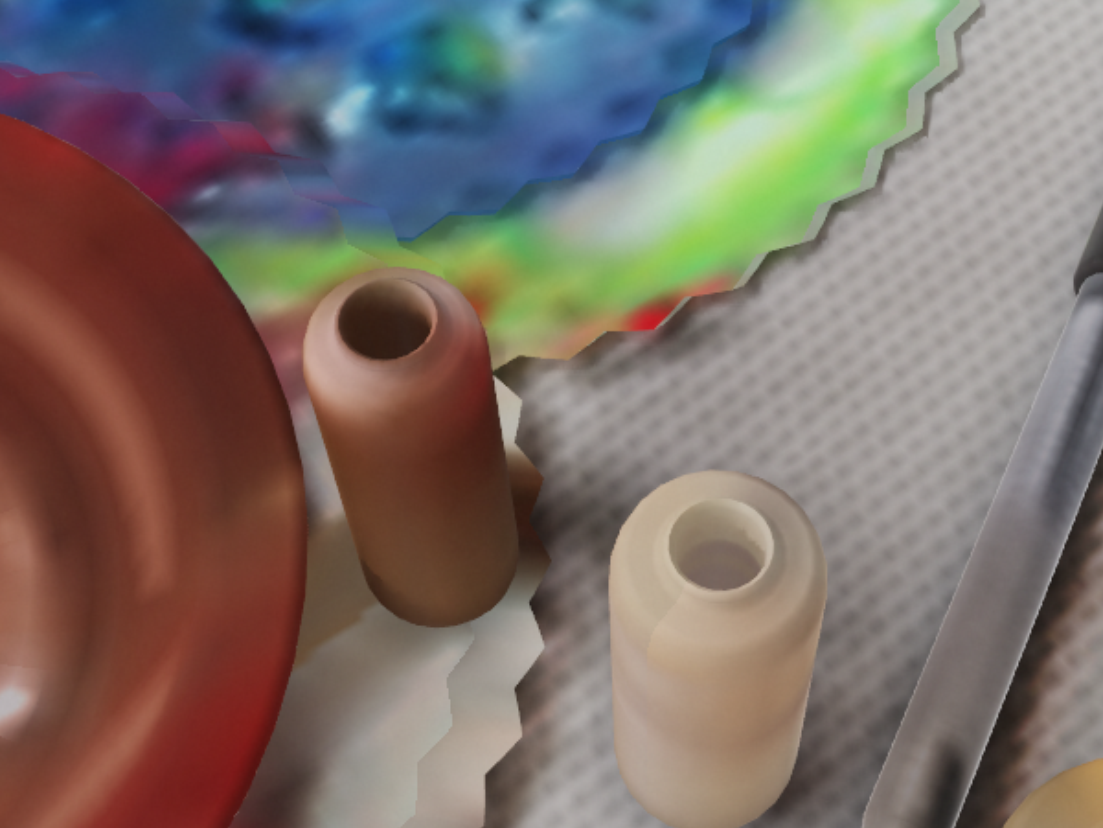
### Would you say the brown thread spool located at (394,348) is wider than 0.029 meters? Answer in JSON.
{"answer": false}

